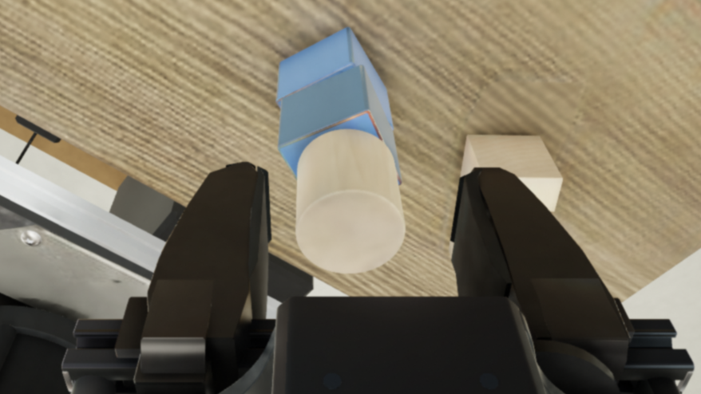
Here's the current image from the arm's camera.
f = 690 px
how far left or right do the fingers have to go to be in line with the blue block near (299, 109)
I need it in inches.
Taken left-right from the claw, the blue block near (299, 109) is located 0.6 inches to the left.

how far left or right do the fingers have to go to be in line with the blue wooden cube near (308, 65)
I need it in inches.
Taken left-right from the claw, the blue wooden cube near (308, 65) is located 0.5 inches to the left.

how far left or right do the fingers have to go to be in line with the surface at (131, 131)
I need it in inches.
Taken left-right from the claw, the surface at (131, 131) is located 3.2 inches to the left.

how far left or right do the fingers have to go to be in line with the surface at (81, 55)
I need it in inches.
Taken left-right from the claw, the surface at (81, 55) is located 3.7 inches to the left.

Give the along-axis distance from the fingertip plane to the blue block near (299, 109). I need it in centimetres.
In the gripper's forward direction, the gap from the tips to the blue block near (299, 109) measures 6.8 centimetres.

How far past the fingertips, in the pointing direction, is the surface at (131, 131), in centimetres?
Along where the gripper points, the separation between its tips and the surface at (131, 131) is 11.0 centimetres.

